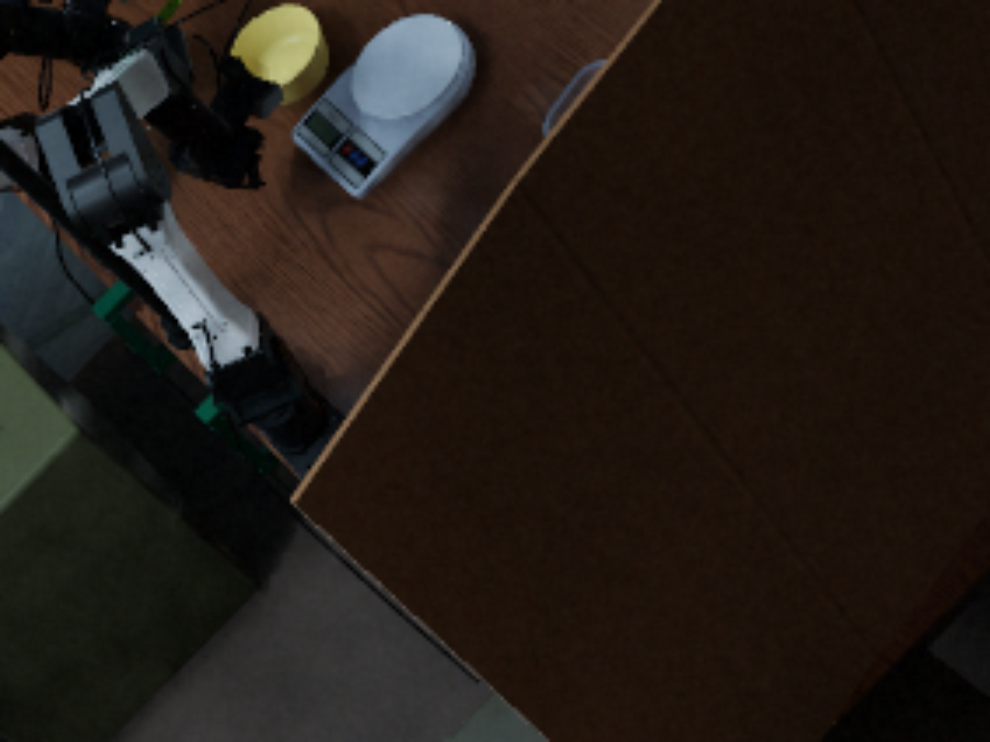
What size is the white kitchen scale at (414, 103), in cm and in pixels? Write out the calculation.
True size ≈ 21.9 cm
Edge pixels: (322, 165), (459, 28)
Size in the image = √((459 - 322)² + (165 - 28)²) = 194 px
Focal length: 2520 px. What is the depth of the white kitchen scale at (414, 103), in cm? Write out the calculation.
Depth = focal length · true size / size in the image = 2520 · 21.9 / 194 = 284.5 cm
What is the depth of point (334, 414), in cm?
269.9
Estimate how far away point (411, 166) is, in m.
2.851
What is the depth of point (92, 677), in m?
3.548
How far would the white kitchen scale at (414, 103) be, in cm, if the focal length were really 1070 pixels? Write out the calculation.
Depth = focal length · true size / size in the image = 1070 · 21.9 / 194 = 120.8 cm
